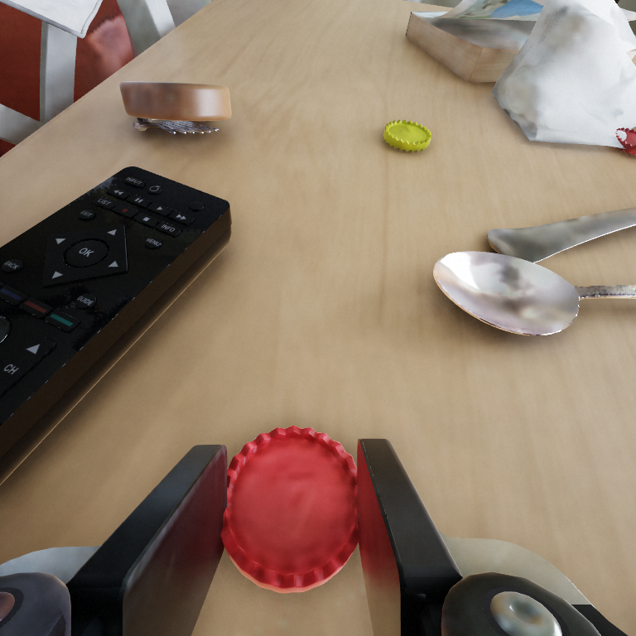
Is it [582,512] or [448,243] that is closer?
[582,512]

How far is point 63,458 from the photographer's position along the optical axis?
0.102 m

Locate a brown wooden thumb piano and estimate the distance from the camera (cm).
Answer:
[146, 102], 18.4 cm

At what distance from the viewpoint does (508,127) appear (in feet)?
0.854

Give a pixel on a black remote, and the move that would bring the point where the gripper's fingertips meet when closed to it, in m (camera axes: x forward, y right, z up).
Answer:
(129, 244), offset (0.050, -0.063, 0.063)

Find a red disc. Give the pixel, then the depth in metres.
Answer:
(285, 516), 0.070 metres

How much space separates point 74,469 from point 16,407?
2.8cm

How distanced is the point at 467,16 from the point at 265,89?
0.740 feet

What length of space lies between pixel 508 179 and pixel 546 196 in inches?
0.98

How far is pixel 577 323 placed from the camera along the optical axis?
0.150 metres

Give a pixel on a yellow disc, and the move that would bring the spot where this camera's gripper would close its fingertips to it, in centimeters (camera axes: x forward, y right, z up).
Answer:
(398, 133), offset (15.9, 6.1, 16.4)

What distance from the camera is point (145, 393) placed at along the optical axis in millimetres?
116

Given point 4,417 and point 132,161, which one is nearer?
point 4,417

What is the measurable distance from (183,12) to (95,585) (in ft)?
4.648

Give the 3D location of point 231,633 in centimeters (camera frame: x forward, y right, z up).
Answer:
(8.3, -2.1, -7.8)

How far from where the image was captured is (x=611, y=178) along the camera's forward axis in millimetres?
228

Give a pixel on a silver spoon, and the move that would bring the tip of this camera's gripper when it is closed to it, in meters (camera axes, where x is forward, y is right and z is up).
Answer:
[483,277], offset (0.084, 0.082, 0.055)

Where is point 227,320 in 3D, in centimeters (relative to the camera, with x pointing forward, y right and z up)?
(13.6, -3.7, -0.1)

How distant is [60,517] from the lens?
0.094 meters

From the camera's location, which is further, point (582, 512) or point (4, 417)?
point (582, 512)

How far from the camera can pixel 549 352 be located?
0.459 ft

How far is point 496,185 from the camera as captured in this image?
8.30 inches
